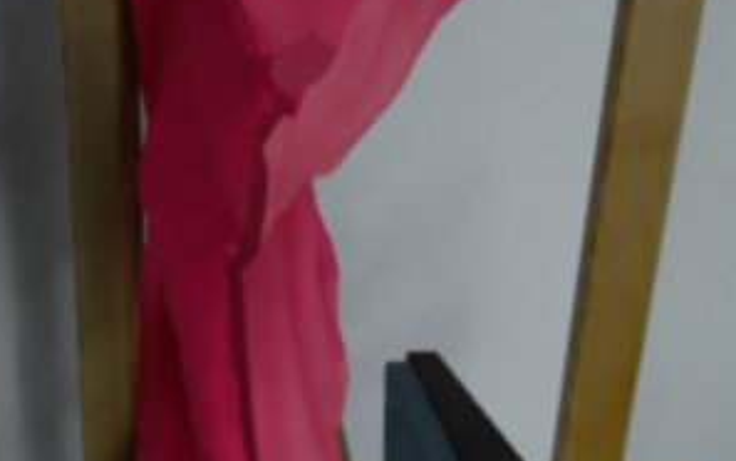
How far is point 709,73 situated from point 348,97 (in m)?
0.542

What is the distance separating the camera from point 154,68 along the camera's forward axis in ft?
0.782

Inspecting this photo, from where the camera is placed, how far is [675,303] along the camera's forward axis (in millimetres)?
771

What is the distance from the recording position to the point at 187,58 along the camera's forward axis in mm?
203

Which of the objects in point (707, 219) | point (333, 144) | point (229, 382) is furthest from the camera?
point (707, 219)

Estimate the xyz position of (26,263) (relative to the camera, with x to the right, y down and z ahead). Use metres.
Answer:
(-0.096, 0.010, 0.366)

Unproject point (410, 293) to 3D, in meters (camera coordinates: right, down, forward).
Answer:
(0.017, 0.027, 0.568)

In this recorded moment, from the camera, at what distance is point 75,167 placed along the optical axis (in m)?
0.240

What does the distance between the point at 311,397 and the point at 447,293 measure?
13.40 inches

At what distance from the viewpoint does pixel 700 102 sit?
71.1 centimetres

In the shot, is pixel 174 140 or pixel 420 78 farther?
pixel 420 78

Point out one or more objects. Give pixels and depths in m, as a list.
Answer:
- wooden rack [652, 35]: 0.356 m

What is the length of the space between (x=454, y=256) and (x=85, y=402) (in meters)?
0.338

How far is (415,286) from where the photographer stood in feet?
1.867

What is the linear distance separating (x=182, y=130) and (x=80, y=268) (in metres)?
0.056

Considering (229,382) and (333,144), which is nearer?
(333,144)

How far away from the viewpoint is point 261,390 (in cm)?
22.8

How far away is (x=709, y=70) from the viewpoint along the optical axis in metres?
0.700
